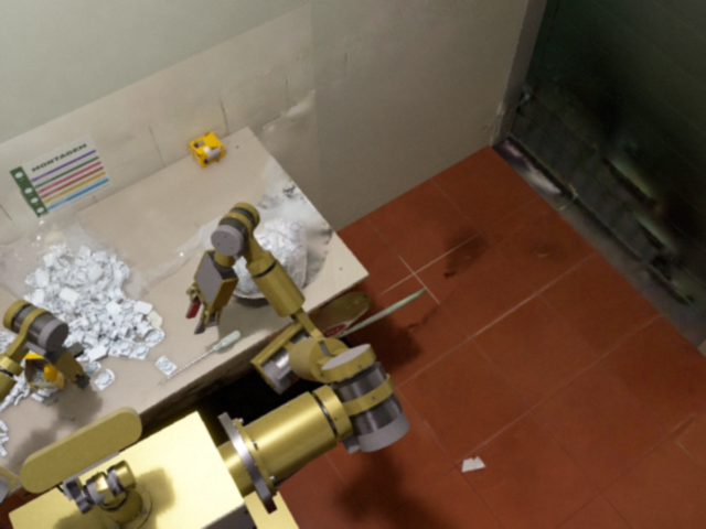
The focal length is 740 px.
the yellow box @ (x=206, y=152) width across - 0.1 meters
the yellow box @ (x=206, y=152) depth (from camera) - 2.0 meters
